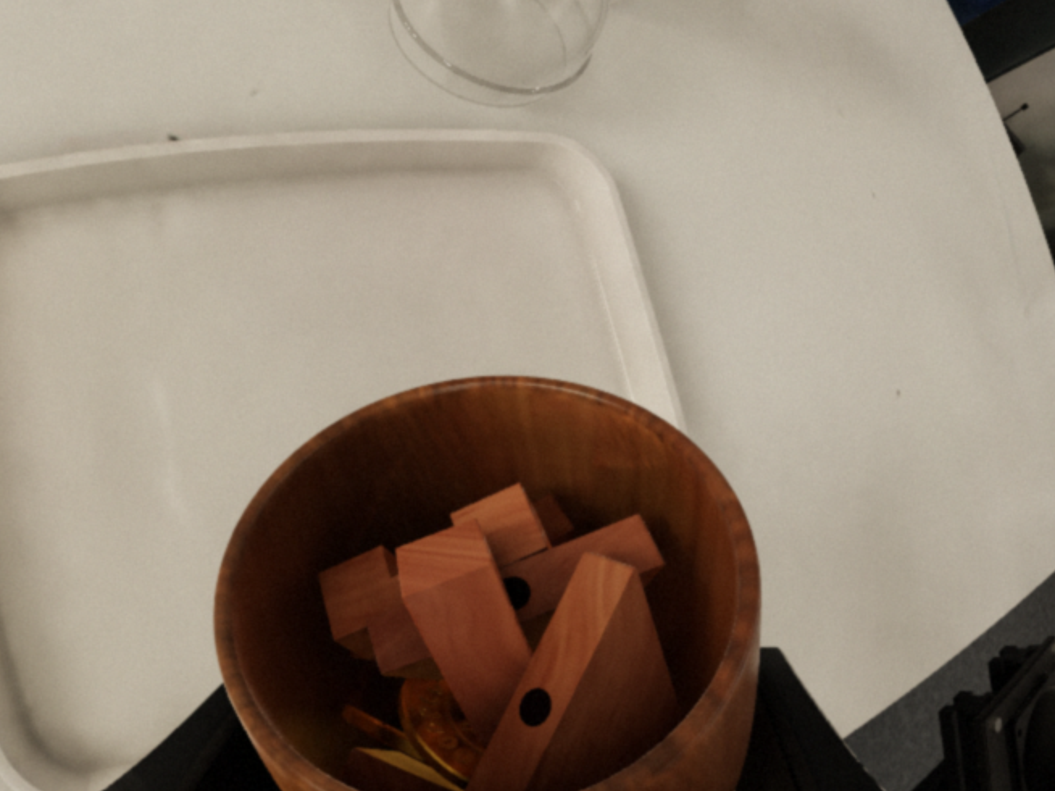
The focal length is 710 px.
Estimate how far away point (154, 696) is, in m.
0.154
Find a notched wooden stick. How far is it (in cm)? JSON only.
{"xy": [465, 583], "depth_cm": 8.3}
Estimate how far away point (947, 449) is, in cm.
37.6
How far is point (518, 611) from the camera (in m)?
0.096
